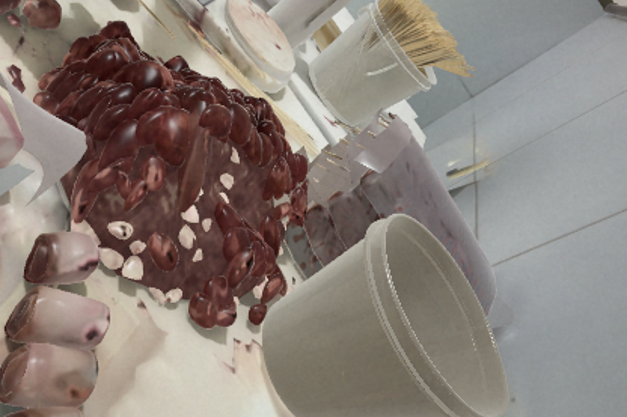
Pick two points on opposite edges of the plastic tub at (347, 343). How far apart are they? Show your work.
Actual size ~ 22.0 cm
Opposite edges: (280, 398), (477, 300)
Size in pixels = sqrt((477 - 280)**2 + (398 - 300)**2) = 220 px
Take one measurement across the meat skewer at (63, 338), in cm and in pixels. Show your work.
Actual size ~ 5.7 cm
Opposite edges: (4, 328), (97, 345)
Size in pixels = sqrt((97 - 4)**2 + (345 - 328)**2) = 95 px
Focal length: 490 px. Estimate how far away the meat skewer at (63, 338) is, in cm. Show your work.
Distance = focal length * actual size / size in pixels = 490 * 5.7 / 95 = 29.4 cm
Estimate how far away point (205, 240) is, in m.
0.44
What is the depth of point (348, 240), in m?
0.54
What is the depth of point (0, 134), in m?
0.31
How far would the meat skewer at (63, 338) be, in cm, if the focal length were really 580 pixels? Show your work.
Distance = focal length * actual size / size in pixels = 580 * 5.7 / 95 = 34.8 cm
